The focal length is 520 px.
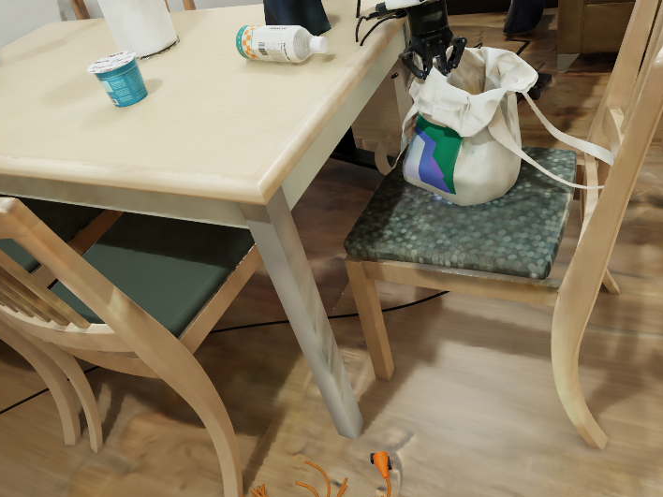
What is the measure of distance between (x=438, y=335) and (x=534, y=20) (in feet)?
6.280

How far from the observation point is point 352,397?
46.36 inches

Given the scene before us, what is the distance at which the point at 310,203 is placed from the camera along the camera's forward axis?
1.943 meters

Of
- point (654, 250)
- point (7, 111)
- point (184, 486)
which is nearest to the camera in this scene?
point (7, 111)

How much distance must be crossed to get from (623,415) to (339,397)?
615 millimetres

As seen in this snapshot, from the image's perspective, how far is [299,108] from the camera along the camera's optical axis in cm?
85.5

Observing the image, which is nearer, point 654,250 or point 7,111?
point 7,111

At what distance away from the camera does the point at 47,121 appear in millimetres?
1059

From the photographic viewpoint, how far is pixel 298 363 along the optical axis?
4.702ft

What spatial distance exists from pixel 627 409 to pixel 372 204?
2.334 ft

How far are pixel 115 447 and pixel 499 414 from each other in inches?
37.62

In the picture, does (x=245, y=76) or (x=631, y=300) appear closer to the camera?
(x=245, y=76)

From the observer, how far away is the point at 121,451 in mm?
1362

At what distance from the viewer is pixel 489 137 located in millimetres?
949

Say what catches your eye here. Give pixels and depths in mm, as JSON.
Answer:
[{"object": "chair", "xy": [144, 295], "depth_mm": 1069}, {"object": "white cloth bag", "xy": [464, 149], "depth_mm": 954}]

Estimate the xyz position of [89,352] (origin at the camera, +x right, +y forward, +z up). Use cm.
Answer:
(-47.4, 104.2, -20.1)

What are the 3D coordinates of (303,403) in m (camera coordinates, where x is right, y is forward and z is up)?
(-0.068, 1.341, -0.387)

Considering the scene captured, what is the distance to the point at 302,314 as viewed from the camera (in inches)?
36.86
